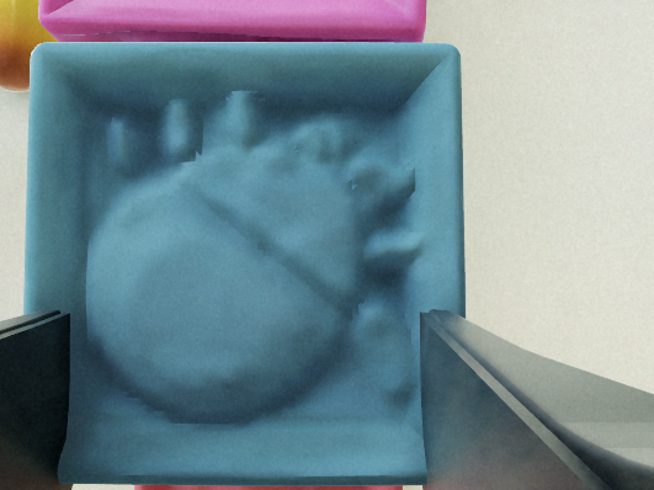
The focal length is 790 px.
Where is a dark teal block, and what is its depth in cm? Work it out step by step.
Position in the image: (196, 182)
Edges: (244, 41), (244, 486)
Span in pixels = 486 - 41 = 445 px
Physical span ~ 5.5 cm
Distance from the camera = focal length * physical span / span in pixels = 790 * 5.5 / 445 = 9.8 cm
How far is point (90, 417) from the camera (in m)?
0.098
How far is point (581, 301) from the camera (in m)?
0.215
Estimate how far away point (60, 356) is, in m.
0.094
